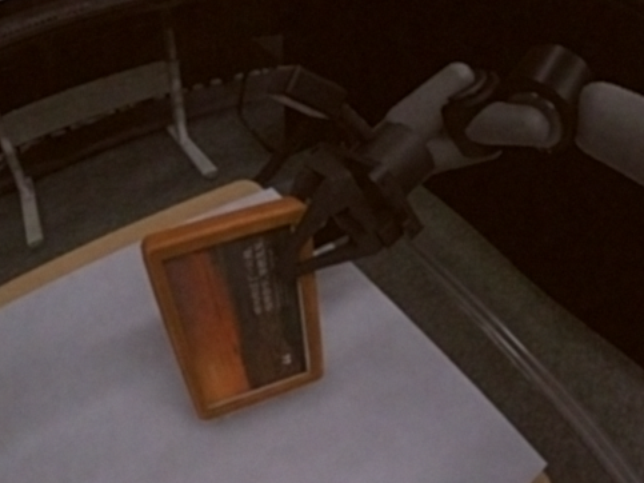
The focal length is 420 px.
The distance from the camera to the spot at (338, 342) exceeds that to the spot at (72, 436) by 112 mm.
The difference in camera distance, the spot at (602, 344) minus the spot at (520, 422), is 211 mm.
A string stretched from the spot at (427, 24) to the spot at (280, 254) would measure 1242 mm.
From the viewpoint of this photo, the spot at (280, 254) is 305 mm away.
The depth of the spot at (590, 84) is 243 mm.
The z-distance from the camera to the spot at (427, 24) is 1242 mm.
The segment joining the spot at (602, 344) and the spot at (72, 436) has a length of 1497 mm.
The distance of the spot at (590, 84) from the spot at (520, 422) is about 1018 mm.
